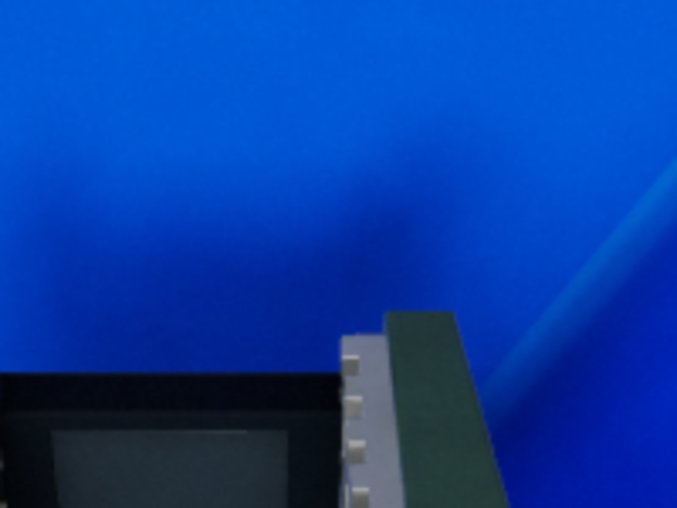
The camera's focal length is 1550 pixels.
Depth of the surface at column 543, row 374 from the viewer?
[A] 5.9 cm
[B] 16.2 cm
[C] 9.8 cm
B
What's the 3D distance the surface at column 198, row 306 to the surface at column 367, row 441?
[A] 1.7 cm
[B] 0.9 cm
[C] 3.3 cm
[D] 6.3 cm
D
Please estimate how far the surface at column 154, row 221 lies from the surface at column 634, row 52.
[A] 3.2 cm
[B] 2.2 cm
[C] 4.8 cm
C
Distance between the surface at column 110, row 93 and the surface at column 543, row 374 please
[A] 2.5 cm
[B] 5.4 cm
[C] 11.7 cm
B
